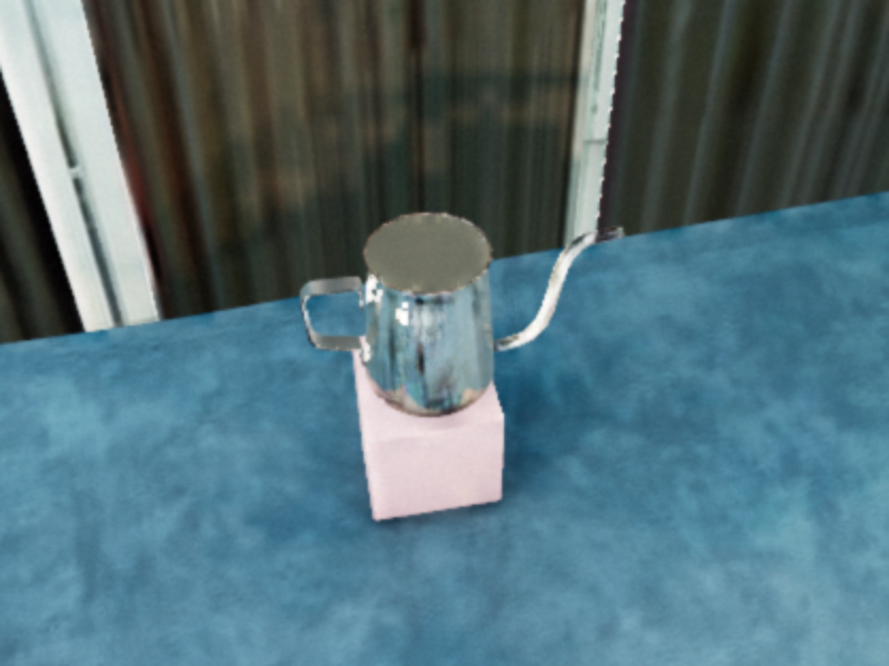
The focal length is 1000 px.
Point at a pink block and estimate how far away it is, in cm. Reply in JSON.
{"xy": [447, 464], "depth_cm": 52.4}
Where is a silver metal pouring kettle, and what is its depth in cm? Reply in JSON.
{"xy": [413, 360], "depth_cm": 49.1}
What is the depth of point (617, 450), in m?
0.577
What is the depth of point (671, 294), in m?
0.682
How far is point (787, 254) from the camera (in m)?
0.714
